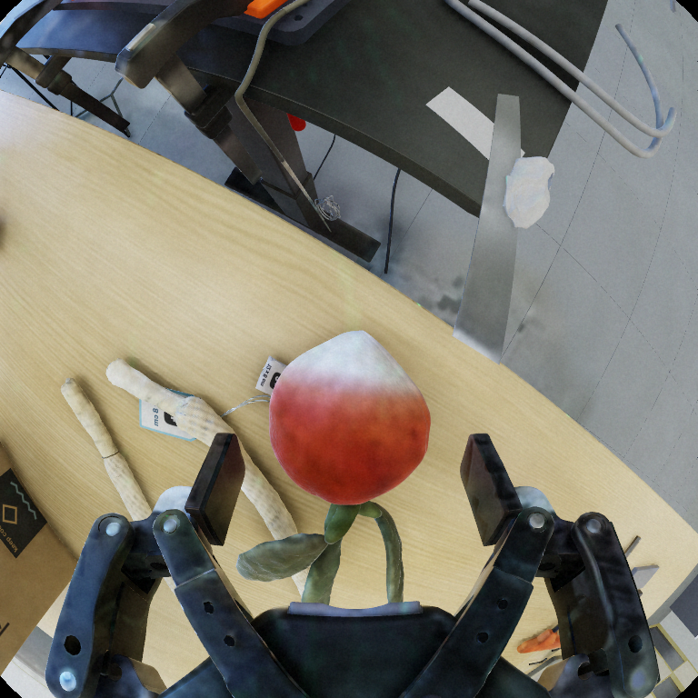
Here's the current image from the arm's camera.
1. which of pixel (x=653, y=545) and the white rope at (x=203, y=417) does the camera see from farther away
Pixel (x=653, y=545), it's more distant.
2. Find the distance between pixel (x=314, y=229) and the camera.
I'd say 41.4 inches.
3. Give me the depth of pixel (x=89, y=416).
Somewhere near 6.9 inches.
4. If I'm looking through this camera, how far away is pixel (x=114, y=461)?
Maybe 7.3 inches.
5. So how far away from us is pixel (x=20, y=354) in this picture?
It's 7.0 inches away.
6. Can you estimate how far pixel (x=314, y=229) is from the white rope at (x=203, y=417)?
Estimated: 38.6 inches.
